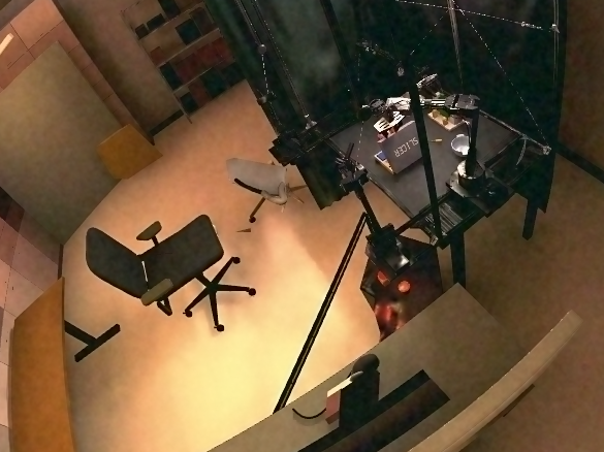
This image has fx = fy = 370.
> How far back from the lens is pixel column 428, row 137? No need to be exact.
1.8 meters, roughly.
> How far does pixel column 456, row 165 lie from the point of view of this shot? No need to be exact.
Maybe 1.7 meters.
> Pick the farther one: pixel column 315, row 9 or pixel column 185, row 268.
Pixel column 185, row 268 is further.
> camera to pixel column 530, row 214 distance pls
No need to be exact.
I'd estimate 1.8 meters.
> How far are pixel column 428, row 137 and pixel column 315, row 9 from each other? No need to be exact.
They're about 1.0 meters apart.
